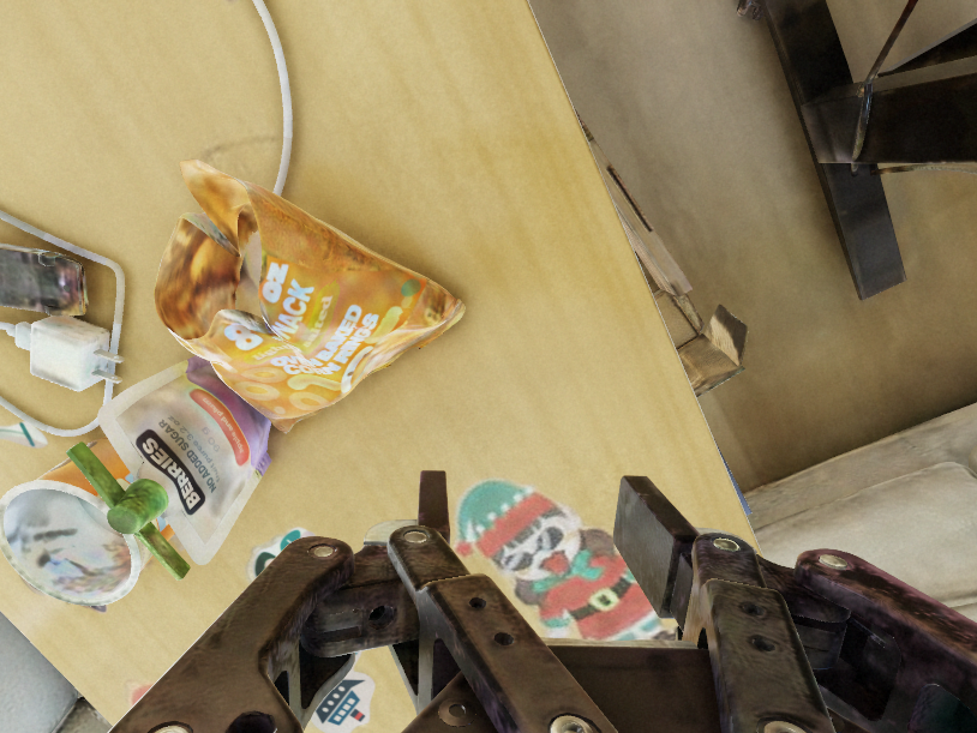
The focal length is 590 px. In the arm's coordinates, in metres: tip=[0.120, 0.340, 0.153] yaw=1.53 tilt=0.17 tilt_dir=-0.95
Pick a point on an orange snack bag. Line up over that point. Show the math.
Orange snack bag: pixel (287, 322)
Spot straight below the gripper: (522, 349)
Gap right in the image ~ -0.095 m
Gap up in the image ~ 0.029 m
Image right, in the arm's axes = (cos(yaw), sin(yaw)) = (cos(1.53), sin(1.53)) = (0.041, 0.999)
Image up, in the arm's axes = (-sin(yaw), cos(yaw)) = (-0.999, 0.041)
Move = gap right * image right + gap up * image up = -0.095 * (0.041, 0.999) + 0.029 * (-0.999, 0.041) = (-0.033, -0.094) m
New position = tip + move = (0.120, 0.340) + (-0.033, -0.094) = (0.087, 0.246) m
Length of the move = sqrt((-0.033)**2 + (-0.094)**2) = 0.100 m
Lined up before the move (within 0.02 m)? 0.100 >= 0.02, so no
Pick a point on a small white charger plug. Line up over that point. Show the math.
Small white charger plug: pixel (60, 348)
Spot straight below the gripper: (522, 349)
Gap right in the image ~ -0.244 m
Gap up in the image ~ -0.008 m
Image right, in the arm's axes = (cos(yaw), sin(yaw)) = (cos(1.53), sin(1.53)) = (0.041, 0.999)
Image up, in the arm's axes = (-sin(yaw), cos(yaw)) = (-0.999, 0.041)
Move = gap right * image right + gap up * image up = -0.244 * (0.041, 0.999) + (-0.008) * (-0.999, 0.041) = (-0.002, -0.244) m
New position = tip + move = (0.120, 0.340) + (-0.002, -0.244) = (0.118, 0.096) m
Length of the move = sqrt((-0.002)**2 + (-0.244)**2) = 0.244 m
Lined up before the move (within 0.02 m)? 0.244 >= 0.02, so no
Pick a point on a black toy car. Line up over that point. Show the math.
Black toy car: pixel (12, 274)
Spot straight below the gripper: (522, 349)
Gap right in the image ~ -0.265 m
Gap up in the image ~ 0.029 m
Image right, in the arm's axes = (cos(yaw), sin(yaw)) = (cos(1.53), sin(1.53)) = (0.041, 0.999)
Image up, in the arm's axes = (-sin(yaw), cos(yaw)) = (-0.999, 0.041)
Move = gap right * image right + gap up * image up = -0.265 * (0.041, 0.999) + 0.029 * (-0.999, 0.041) = (-0.040, -0.264) m
New position = tip + move = (0.120, 0.340) + (-0.040, -0.264) = (0.080, 0.076) m
Length of the move = sqrt((-0.040)**2 + (-0.264)**2) = 0.267 m
Lined up before the move (within 0.02 m)? 0.267 >= 0.02, so no
